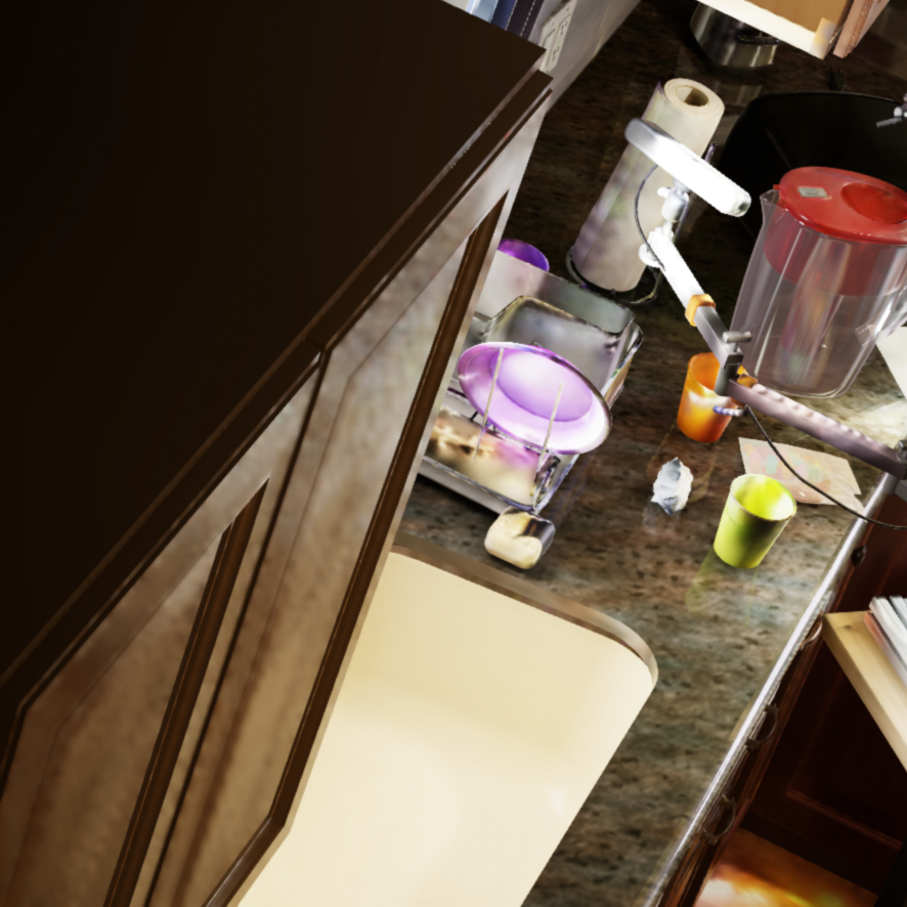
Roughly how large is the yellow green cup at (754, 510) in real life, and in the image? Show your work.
Physical size ~ 11.0 cm
Opposite edges: (720, 557), (776, 481)
Size in pixels = sqrt((776 - 720)**2 + (557 - 481)**2) = 94 px
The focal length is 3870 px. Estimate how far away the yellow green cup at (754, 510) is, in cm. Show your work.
Depth = focal length * physical size / size in pixels = 3870 * 11.0 / 94 = 452.9 cm
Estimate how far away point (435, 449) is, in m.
4.357
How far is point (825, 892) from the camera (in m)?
5.464
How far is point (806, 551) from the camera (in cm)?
451.7
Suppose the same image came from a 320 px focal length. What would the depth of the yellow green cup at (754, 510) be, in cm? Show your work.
Depth = focal length * physical size / size in pixels = 320 * 11.0 / 94 = 37.4 cm
